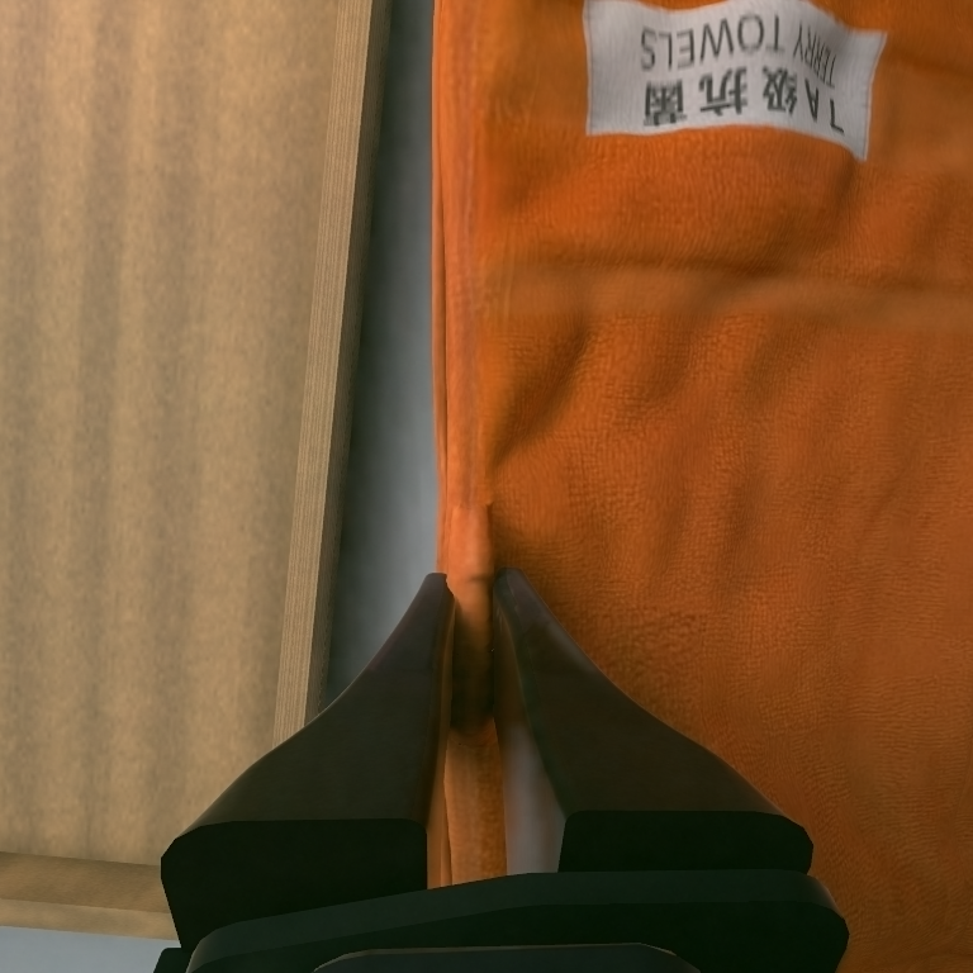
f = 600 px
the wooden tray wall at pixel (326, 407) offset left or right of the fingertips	left: 3.6 centimeters
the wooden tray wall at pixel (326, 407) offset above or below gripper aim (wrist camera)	up: 2.7 centimeters
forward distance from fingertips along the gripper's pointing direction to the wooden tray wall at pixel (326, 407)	4.8 centimeters
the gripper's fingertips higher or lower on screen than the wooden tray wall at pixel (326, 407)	lower
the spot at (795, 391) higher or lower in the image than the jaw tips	higher
